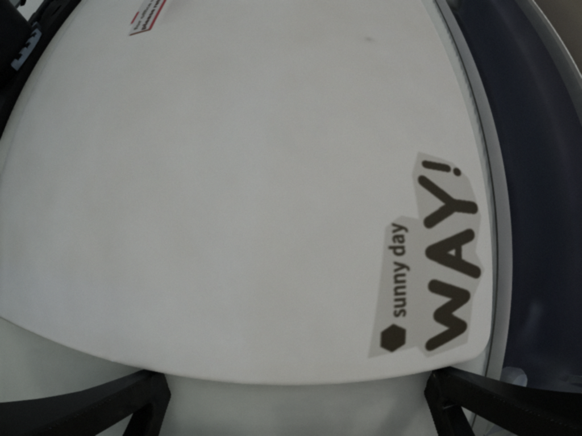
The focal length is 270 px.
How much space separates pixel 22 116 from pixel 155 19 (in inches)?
3.62

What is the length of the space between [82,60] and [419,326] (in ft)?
0.605

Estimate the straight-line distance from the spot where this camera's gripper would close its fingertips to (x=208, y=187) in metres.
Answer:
0.071

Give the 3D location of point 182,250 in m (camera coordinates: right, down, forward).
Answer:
(-0.031, 0.009, 0.071)

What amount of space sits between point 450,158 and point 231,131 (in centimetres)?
7.2

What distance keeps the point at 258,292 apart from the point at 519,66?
1.020 ft

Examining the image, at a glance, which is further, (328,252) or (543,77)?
(543,77)

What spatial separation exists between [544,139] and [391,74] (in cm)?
19.9

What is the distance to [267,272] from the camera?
0.070 meters

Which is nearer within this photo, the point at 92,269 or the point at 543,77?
the point at 92,269

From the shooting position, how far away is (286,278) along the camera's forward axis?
2.73 inches

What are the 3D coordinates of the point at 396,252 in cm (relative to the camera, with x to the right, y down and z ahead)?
(3.0, 1.0, 7.0)

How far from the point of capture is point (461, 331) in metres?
0.065

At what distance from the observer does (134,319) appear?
0.219ft

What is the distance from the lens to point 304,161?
7.6 centimetres

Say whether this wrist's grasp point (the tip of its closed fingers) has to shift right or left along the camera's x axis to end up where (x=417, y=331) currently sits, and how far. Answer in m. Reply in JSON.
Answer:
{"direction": "right", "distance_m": 0.034}

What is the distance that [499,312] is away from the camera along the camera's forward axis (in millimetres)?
77

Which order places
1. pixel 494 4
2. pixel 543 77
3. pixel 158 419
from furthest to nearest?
pixel 494 4 > pixel 543 77 > pixel 158 419

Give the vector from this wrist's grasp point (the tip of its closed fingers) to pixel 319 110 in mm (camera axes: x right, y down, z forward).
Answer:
(6, -91, 6)

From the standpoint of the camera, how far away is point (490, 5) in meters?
0.178

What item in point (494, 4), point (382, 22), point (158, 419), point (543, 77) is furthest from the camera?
point (494, 4)

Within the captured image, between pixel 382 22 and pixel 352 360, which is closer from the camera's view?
pixel 352 360

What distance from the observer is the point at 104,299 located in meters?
0.068

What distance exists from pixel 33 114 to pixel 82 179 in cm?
7.1

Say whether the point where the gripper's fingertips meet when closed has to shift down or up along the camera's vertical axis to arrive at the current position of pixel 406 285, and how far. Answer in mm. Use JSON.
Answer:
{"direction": "up", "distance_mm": 38}

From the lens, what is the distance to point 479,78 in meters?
0.099

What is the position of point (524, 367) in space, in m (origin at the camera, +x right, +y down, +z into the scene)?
(0.208, 0.133, 0.143)
